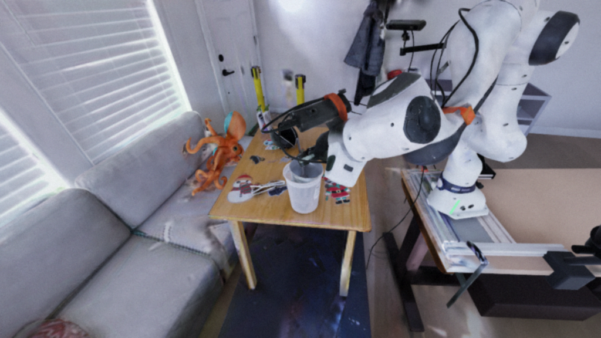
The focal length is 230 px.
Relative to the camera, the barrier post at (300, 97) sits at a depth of 183 cm.
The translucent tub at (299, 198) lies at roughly 65 cm from the camera.
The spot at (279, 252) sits 119 cm from the camera.
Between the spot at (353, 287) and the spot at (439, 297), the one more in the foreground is the spot at (353, 287).
